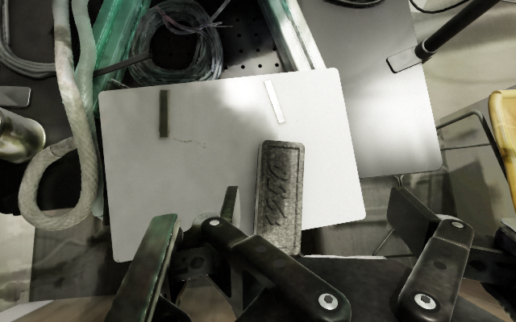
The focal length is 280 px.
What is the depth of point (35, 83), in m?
0.382
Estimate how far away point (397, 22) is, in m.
0.460
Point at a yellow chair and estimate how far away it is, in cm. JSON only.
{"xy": [507, 121], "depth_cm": 66.3}
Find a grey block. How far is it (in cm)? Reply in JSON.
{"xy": [274, 186], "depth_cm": 31.0}
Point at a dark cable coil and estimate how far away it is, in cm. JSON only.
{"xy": [208, 38], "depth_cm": 37.5}
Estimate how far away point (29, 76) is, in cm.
37.6
